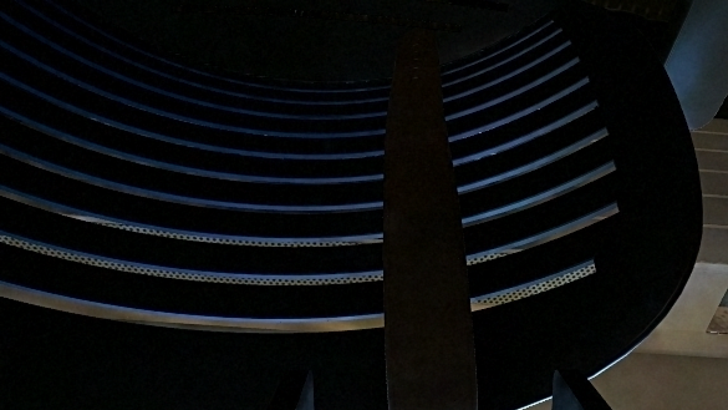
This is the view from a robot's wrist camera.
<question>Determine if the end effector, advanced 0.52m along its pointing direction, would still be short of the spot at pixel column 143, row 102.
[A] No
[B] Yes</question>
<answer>A</answer>
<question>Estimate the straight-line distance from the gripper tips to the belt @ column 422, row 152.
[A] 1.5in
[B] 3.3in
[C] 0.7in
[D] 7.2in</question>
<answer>D</answer>
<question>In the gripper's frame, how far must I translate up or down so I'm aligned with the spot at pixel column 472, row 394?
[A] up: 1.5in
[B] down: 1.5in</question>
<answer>B</answer>
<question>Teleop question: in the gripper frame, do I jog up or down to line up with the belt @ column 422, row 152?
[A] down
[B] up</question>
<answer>B</answer>
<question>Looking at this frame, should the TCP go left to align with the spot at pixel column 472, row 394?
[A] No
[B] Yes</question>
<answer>A</answer>
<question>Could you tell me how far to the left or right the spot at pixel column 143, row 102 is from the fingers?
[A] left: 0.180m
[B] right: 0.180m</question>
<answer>A</answer>
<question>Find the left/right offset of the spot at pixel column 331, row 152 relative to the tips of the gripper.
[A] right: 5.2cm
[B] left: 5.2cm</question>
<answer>B</answer>
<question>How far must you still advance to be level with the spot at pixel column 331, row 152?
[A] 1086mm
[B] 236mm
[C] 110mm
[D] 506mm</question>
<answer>B</answer>
